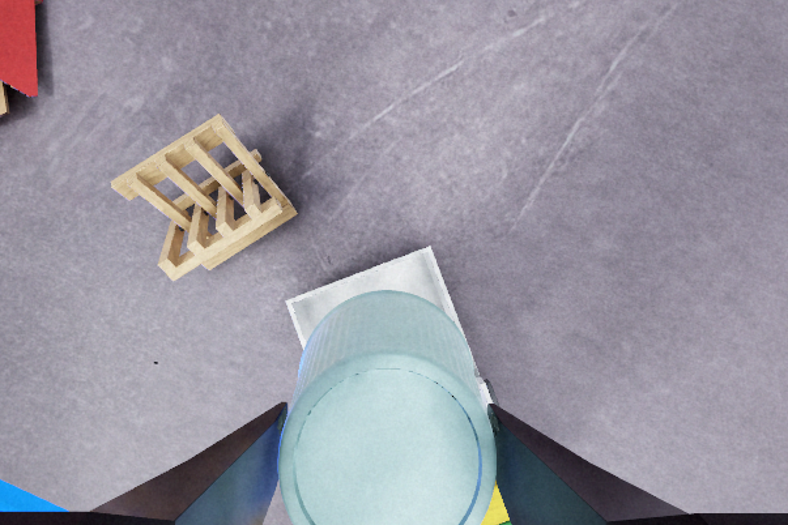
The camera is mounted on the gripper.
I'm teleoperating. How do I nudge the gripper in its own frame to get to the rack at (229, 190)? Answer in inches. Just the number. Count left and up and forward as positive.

4.1, 2.3, 7.0

